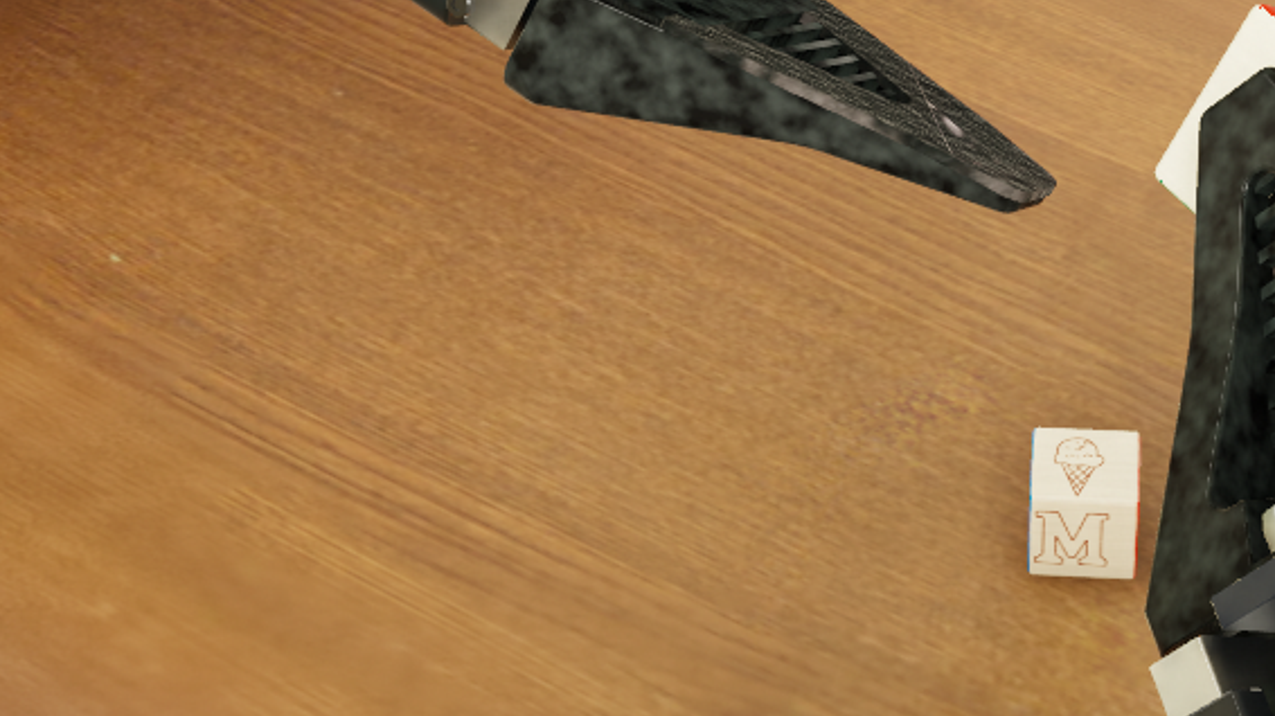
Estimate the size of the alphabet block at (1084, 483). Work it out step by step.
Real size ≈ 4.1 cm
Opposite edges: (1082, 576), (1086, 430)
Apparent size = sqrt((1086 - 1082)^2 + (576 - 430)^2) = 146 px
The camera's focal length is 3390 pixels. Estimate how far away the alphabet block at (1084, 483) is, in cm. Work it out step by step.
Depth = focal length * real size / apparent size = 3390 * 4.1 / 146 = 95.2 cm
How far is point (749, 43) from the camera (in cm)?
51.2
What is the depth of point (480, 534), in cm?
97.3
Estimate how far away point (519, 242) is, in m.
1.08
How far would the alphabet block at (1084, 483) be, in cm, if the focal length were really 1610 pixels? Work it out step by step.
Depth = focal length * real size / apparent size = 1610 * 4.1 / 146 = 45.2 cm
